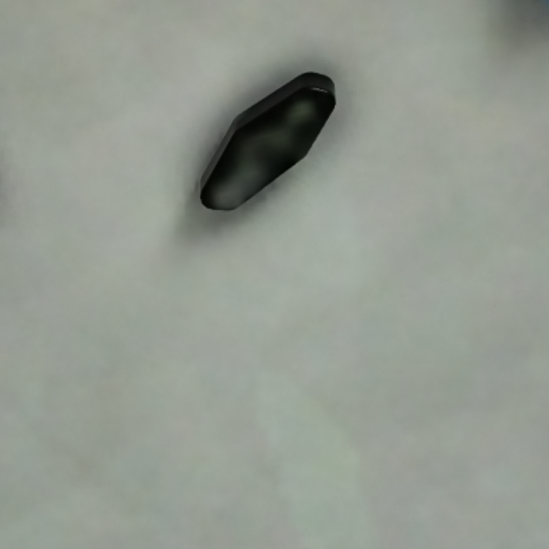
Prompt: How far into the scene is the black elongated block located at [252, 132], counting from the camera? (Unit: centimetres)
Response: 63.9 centimeters

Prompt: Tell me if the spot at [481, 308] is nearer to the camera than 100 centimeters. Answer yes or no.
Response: yes

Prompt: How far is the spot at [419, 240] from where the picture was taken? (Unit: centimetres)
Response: 66.3 centimeters

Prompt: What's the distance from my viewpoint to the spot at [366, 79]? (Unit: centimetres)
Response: 64.4 centimeters

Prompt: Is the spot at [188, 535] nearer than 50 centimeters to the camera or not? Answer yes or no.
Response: no

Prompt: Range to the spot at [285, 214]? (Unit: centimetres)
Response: 65.9 centimeters

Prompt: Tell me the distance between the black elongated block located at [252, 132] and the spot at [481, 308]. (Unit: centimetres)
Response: 6.8 centimeters

